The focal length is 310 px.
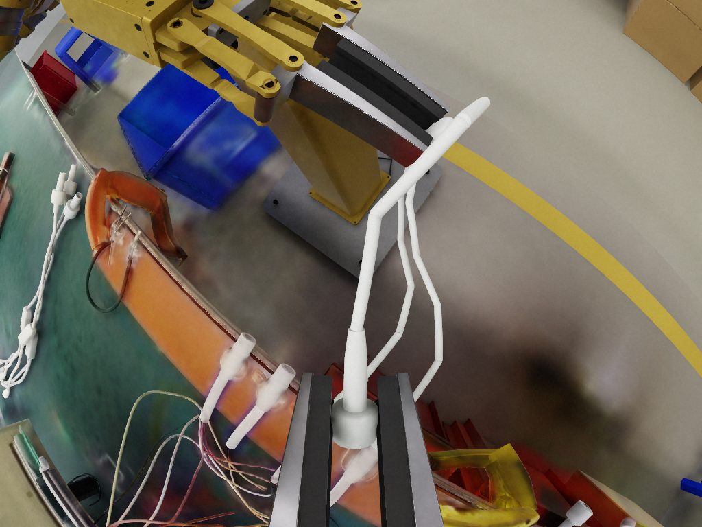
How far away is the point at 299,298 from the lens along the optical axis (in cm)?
98.7

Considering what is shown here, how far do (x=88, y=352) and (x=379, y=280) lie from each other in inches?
31.67

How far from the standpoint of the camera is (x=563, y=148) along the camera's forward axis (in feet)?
2.992

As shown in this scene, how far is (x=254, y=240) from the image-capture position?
104.4 cm

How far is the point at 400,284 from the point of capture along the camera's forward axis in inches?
37.10

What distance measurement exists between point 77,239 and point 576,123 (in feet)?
4.795

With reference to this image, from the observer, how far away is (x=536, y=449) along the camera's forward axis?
0.781 metres

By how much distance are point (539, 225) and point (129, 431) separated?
1110mm

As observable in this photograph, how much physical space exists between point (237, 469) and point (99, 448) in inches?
7.70

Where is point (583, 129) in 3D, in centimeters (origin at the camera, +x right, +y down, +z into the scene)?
(90.8, -52.5, 90.7)

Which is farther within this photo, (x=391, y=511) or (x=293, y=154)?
(x=293, y=154)

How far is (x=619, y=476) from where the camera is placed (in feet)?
2.230

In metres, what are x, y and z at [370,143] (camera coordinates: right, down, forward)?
(0.010, -0.062, 0.154)

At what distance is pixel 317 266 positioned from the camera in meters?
0.993

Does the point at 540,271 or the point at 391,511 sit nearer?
the point at 391,511

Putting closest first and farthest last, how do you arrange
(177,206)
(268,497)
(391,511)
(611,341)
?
(391,511), (268,497), (611,341), (177,206)

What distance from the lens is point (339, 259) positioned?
3.103ft
